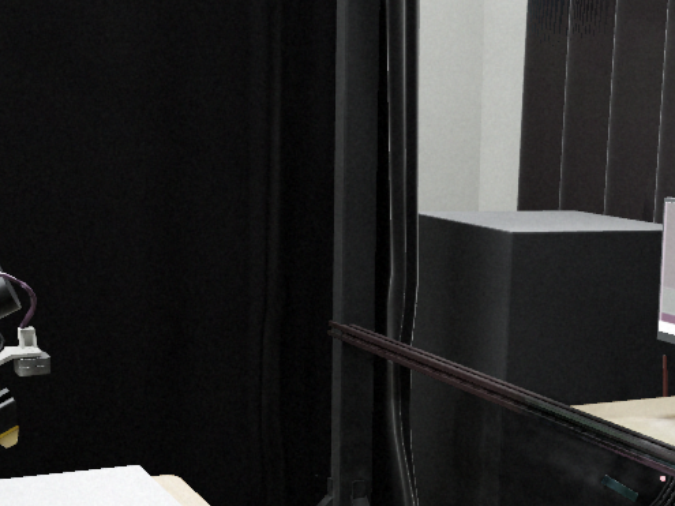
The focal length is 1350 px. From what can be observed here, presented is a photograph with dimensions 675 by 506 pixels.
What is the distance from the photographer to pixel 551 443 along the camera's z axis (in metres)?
3.522

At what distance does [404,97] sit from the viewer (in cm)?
338.1

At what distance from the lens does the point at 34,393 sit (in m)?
3.413

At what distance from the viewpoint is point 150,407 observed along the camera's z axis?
3490 mm

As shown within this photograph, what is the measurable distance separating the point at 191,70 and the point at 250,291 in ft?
1.907

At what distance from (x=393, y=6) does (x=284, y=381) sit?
3.435ft

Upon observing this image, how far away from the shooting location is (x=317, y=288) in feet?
11.946

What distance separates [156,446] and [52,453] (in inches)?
10.21

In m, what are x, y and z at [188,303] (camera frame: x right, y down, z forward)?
(-0.380, 0.131, 3.489)

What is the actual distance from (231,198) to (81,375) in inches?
23.07

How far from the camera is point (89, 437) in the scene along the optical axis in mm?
3476

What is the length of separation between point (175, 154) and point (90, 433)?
743mm

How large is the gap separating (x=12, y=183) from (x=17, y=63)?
284 millimetres

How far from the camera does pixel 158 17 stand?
3.333 m

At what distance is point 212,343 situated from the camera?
3522 mm

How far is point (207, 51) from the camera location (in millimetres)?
3401

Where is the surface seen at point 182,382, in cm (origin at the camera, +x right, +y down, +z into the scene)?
(-40.3, 33.7, 351.8)

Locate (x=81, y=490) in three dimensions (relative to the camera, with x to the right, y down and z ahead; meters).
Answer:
(-0.489, 0.454, 2.594)
